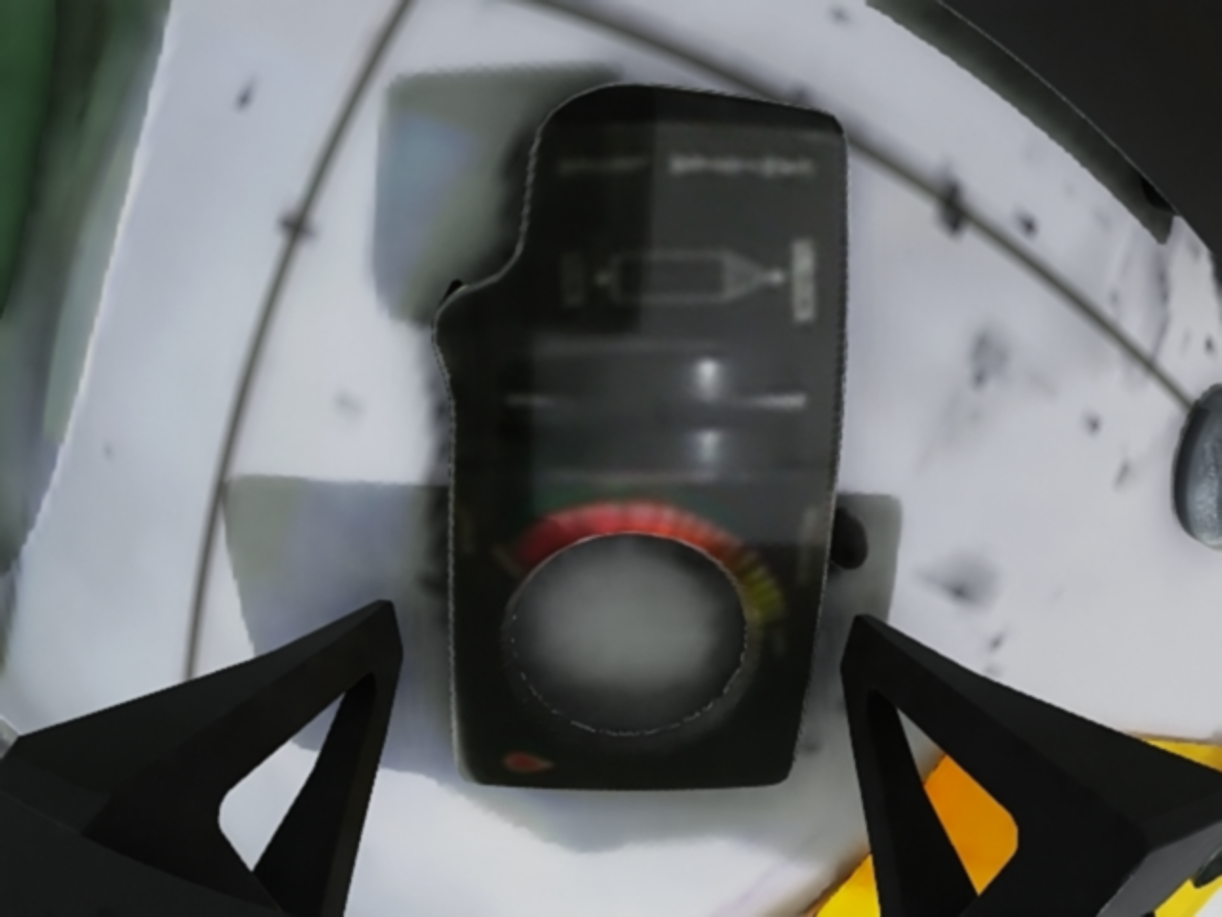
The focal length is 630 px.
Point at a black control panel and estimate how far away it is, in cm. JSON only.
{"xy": [736, 277], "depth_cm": 9.3}
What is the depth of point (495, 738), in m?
0.114
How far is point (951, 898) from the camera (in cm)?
7.5
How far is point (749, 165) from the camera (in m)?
0.088
